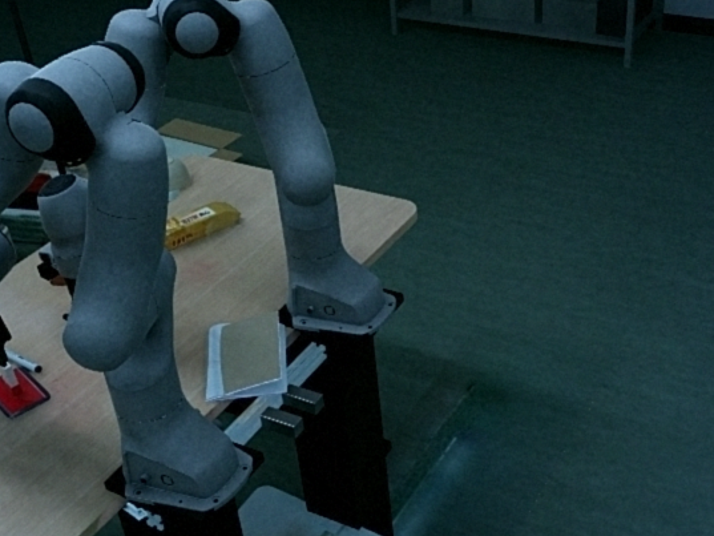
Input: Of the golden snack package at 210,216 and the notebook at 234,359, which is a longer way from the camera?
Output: the golden snack package
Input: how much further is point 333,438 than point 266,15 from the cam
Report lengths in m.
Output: 0.47 m
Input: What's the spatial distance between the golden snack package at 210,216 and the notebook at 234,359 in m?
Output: 0.50 m
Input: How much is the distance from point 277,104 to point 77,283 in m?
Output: 0.50 m
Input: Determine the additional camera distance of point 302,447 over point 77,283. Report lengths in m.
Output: 0.79 m
